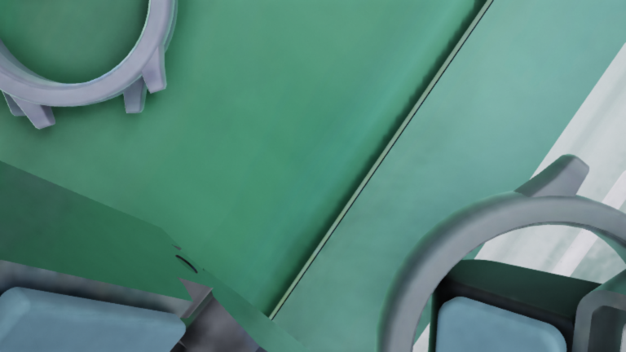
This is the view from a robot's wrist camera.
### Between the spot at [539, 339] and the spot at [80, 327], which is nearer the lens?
The spot at [80, 327].

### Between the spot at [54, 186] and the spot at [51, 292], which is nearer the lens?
The spot at [51, 292].

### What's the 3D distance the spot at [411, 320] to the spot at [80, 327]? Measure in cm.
About 5.4 centimeters.

